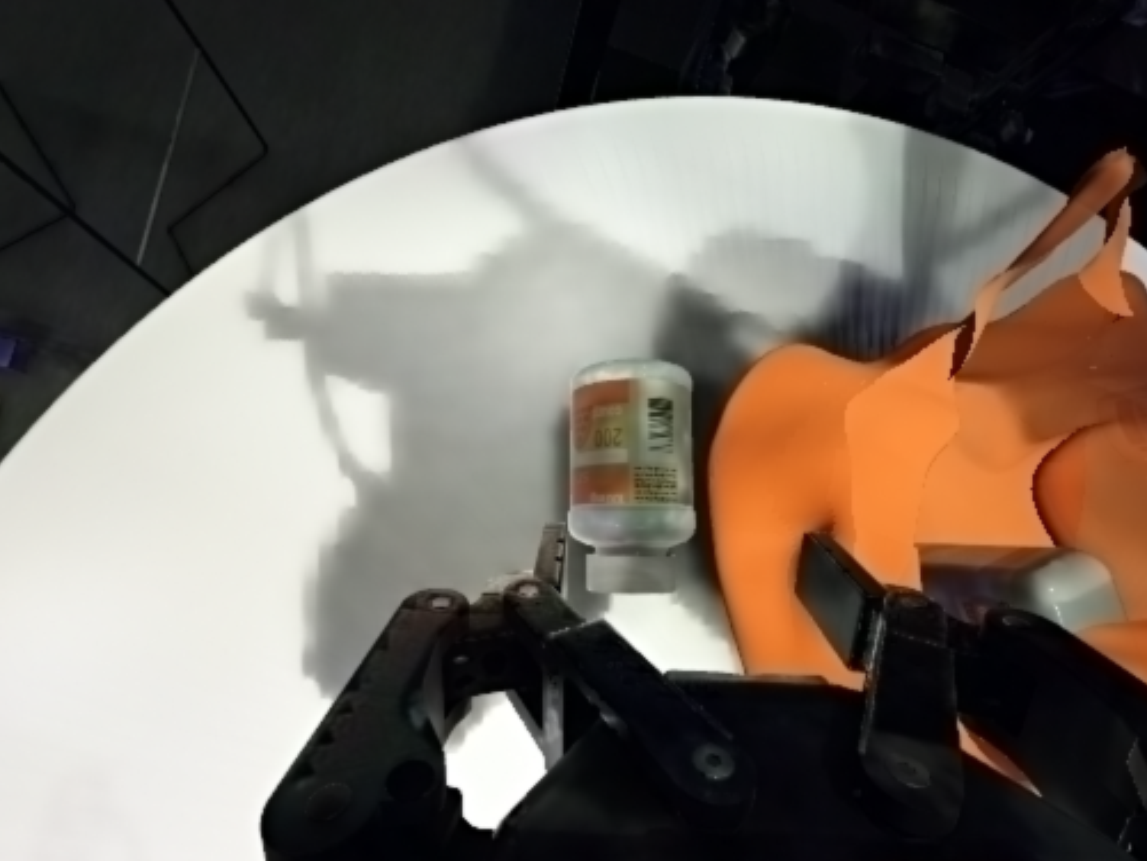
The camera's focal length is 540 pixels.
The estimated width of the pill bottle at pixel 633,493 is 5.2 centimeters.
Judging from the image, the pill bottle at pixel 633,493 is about 8.1 centimeters long.
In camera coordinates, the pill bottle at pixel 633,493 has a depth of 21.7 centimeters.
